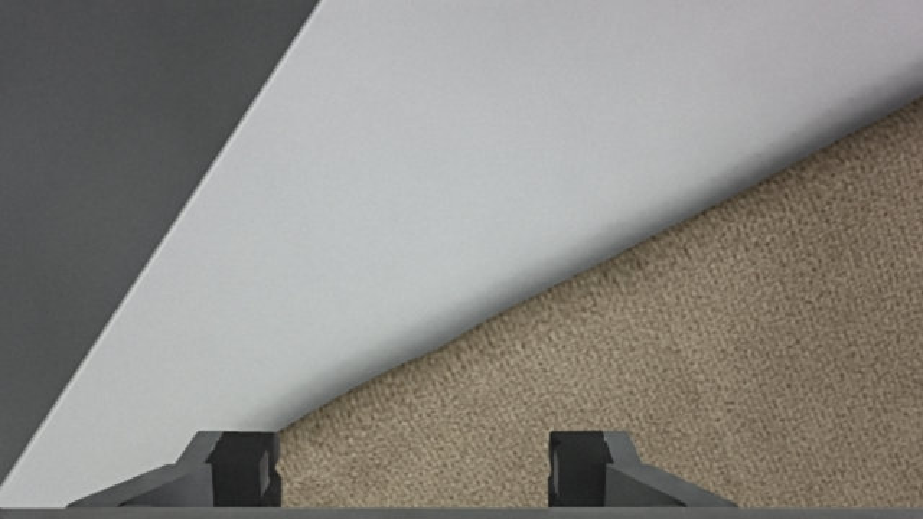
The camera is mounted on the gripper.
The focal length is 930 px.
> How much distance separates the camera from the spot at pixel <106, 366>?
14.3 inches
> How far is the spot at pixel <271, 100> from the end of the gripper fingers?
7.7 inches
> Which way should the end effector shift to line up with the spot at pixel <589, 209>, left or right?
Right
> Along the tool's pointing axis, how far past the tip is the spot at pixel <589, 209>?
7.3 inches
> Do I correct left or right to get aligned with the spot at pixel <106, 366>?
Left
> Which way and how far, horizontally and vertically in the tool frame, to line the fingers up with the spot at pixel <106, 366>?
5.1 inches to the left and 1.7 inches down
